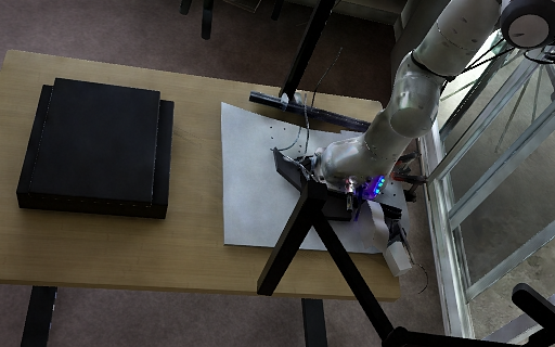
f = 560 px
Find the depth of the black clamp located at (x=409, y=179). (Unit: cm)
165 cm
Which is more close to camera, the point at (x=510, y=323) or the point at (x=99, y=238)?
the point at (x=99, y=238)
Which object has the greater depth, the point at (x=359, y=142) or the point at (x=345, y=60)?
the point at (x=345, y=60)
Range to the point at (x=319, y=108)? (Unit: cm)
173 cm
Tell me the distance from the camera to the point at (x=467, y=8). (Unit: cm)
110 cm
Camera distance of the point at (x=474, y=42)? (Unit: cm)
114 cm
